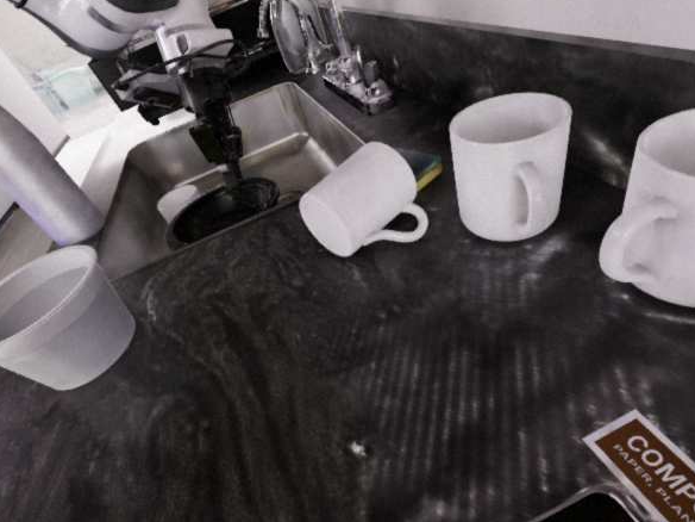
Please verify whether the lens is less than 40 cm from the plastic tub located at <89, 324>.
Yes

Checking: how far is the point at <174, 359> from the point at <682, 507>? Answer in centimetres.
32.3 cm

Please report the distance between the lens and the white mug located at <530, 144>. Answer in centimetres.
24.3 cm

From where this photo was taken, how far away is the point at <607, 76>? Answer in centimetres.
28.4 cm

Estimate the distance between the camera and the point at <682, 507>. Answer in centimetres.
16.7 cm

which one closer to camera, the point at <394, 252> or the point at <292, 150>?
The point at <394, 252>

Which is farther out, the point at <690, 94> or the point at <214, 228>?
The point at <214, 228>

